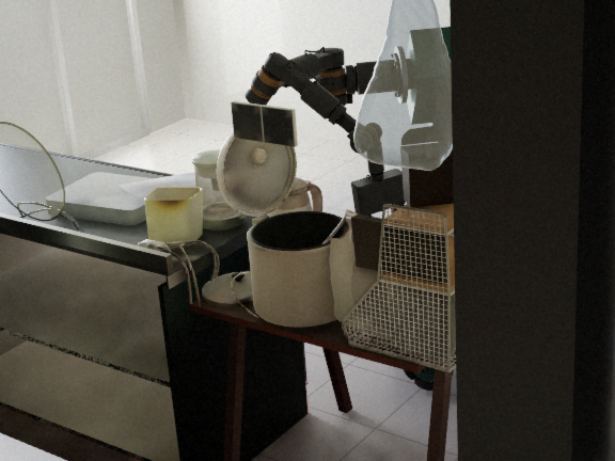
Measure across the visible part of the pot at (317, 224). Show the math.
True size ≈ 10.7 cm
Edges: (295, 211), (295, 250)
Apparent size = 250 - 211 = 39 px
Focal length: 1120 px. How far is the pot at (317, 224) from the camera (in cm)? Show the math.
Distance = focal length × true size / apparent size = 1120 × 10.7 / 39 = 307.3 cm
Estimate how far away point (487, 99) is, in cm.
218.4
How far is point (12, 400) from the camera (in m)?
3.63
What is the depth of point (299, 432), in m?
3.56
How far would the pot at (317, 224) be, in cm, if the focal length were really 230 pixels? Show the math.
Distance = focal length × true size / apparent size = 230 × 10.7 / 39 = 63.1 cm
